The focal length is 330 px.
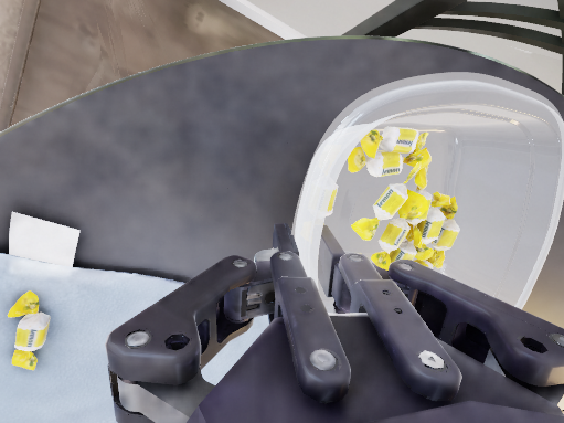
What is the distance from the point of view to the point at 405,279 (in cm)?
12.3

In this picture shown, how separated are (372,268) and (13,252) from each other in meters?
0.209

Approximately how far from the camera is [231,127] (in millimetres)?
217

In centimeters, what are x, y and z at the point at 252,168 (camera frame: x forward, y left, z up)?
(23.2, 2.2, 3.1)

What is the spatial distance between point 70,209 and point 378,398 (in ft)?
0.668

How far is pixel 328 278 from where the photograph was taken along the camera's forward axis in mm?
145

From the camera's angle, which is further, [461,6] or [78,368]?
[461,6]

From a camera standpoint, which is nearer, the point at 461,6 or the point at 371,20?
the point at 461,6

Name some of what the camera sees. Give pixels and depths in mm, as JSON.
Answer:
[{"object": "sweet", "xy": [394, 167], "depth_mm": 204}]

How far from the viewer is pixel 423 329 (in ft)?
0.286

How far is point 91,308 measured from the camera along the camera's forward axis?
0.220m

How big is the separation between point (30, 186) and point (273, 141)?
0.510 feet

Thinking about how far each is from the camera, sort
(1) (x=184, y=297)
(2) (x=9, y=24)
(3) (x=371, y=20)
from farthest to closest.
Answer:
(2) (x=9, y=24)
(3) (x=371, y=20)
(1) (x=184, y=297)

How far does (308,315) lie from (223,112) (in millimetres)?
163

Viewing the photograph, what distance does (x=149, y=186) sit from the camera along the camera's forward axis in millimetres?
211

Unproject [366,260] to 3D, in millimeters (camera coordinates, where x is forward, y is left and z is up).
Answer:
(131, -33, -19)

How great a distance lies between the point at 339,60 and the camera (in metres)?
0.229

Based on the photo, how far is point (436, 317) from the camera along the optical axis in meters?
0.126
